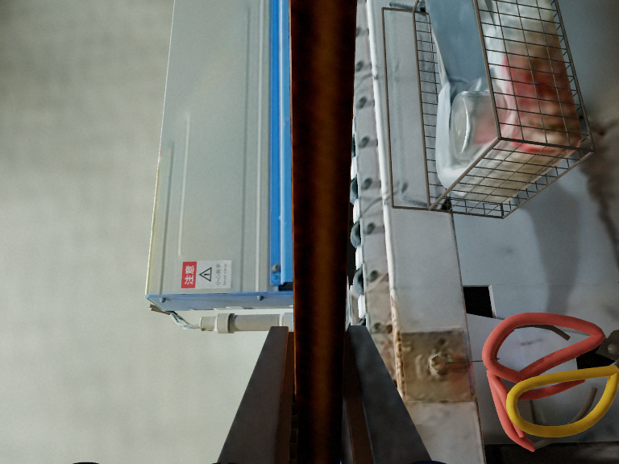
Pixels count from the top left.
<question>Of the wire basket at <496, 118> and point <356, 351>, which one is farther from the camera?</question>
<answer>The wire basket at <496, 118></answer>
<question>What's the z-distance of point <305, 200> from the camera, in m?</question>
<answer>0.075 meters</answer>
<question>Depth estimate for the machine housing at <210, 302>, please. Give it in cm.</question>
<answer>61.5 centimeters</answer>
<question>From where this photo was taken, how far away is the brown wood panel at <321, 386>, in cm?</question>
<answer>9.0 centimeters</answer>
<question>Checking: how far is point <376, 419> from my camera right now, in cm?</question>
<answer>8.3 centimeters</answer>
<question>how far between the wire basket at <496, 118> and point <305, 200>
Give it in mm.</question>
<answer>346 millimeters</answer>
